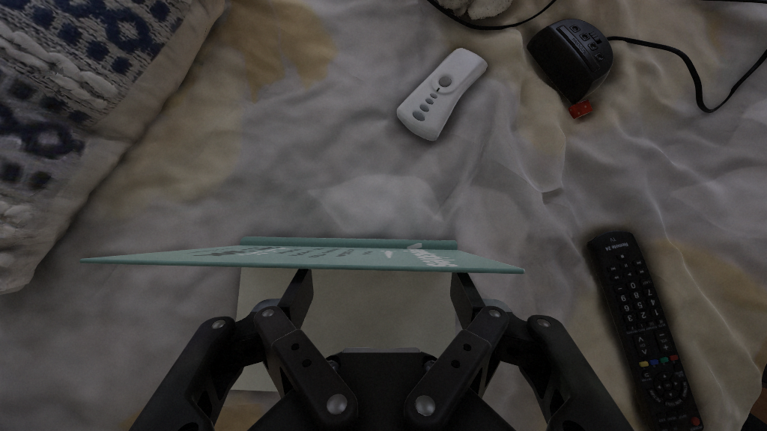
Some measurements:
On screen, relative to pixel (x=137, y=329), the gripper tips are higher.
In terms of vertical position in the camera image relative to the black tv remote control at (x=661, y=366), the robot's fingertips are further up.
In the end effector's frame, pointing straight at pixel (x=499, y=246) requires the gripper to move down.
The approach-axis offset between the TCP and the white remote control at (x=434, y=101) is 19.2 centimeters.
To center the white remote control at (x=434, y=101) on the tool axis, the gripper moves 6.2 centimeters right and 11.0 centimeters up.
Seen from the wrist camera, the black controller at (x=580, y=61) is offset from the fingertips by 22.9 centimeters right.
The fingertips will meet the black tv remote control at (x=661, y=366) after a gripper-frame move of 29.1 centimeters right, 15.0 centimeters down and 5.3 centimeters forward.
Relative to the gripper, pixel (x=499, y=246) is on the right.
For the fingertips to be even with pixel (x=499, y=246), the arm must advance 13.3 centimeters.
